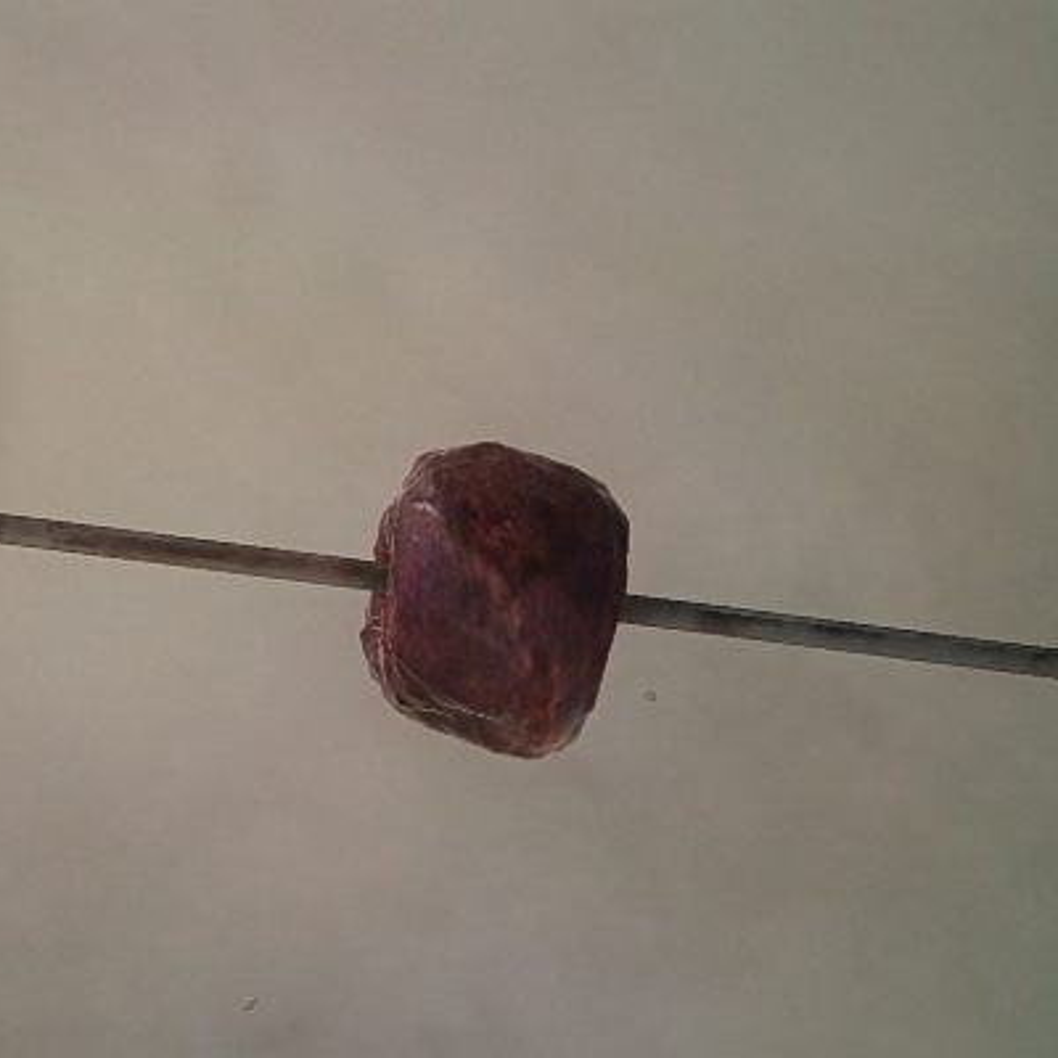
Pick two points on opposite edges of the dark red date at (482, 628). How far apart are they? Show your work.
Real span ≈ 2.7 cm
Endpoints: (452, 737), (532, 452)
Span in the image = √((532 - 452)² + (737 - 452)²) = 296 px
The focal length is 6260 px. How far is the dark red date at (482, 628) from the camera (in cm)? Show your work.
Depth = focal length × real span / span in the image = 6260 × 2.7 / 296 = 57.1 cm
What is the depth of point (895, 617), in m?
0.680
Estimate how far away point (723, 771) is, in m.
0.675
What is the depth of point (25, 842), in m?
0.675
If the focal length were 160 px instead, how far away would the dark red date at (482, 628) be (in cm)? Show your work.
Depth = focal length × real span / span in the image = 160 × 2.7 / 296 = 1.5 cm
